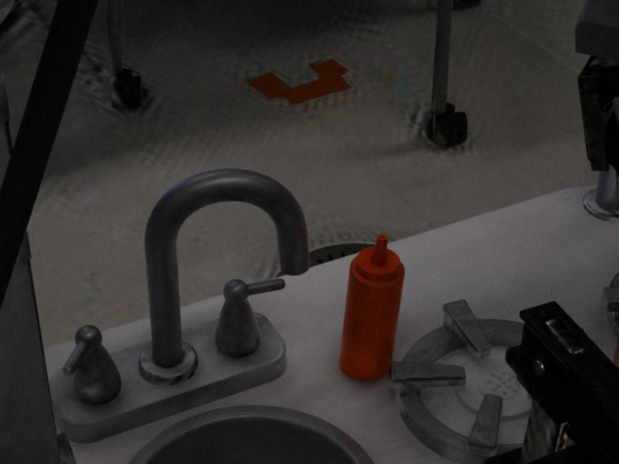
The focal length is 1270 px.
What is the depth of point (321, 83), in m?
2.044
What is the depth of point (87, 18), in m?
0.104
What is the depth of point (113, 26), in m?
1.926
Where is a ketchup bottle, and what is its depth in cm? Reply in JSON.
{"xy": [382, 308], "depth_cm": 80.7}
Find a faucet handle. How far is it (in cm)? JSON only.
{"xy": [233, 323], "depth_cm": 83.1}
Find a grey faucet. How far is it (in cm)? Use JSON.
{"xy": [262, 188], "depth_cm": 75.4}
